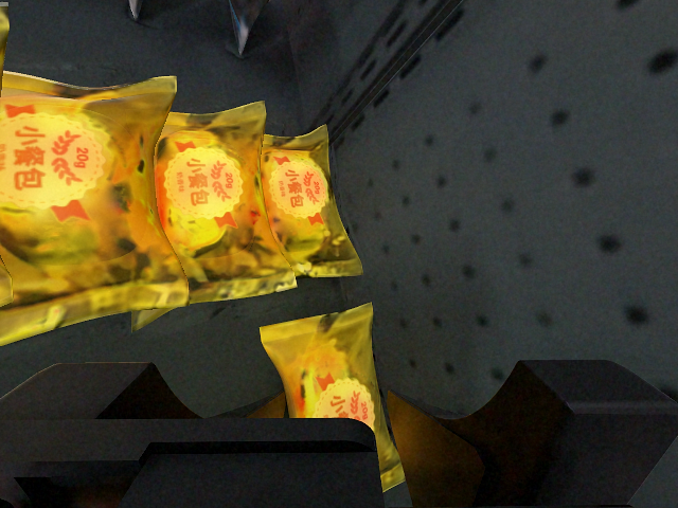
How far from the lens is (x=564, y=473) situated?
4.2 cm

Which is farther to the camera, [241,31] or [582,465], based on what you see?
[241,31]

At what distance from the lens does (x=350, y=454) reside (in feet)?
0.10

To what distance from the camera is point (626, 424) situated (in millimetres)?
37

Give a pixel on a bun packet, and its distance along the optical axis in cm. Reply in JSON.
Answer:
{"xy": [215, 240], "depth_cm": 12.6}

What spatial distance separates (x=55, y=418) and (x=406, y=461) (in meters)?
0.12

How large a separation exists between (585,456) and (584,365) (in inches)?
0.57

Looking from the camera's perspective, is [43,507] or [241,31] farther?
[241,31]

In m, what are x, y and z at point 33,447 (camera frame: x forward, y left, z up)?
(0.030, 0.038, -0.024)

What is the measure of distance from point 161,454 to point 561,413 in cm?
5.8

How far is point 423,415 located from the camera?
8.8 cm

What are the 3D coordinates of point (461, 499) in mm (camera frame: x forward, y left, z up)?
(64, -33, -66)

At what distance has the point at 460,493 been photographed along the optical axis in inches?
2.55

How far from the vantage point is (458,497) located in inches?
2.59

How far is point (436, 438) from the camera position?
0.255 ft

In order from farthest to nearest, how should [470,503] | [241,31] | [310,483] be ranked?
1. [241,31]
2. [470,503]
3. [310,483]

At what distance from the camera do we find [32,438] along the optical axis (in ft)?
0.10
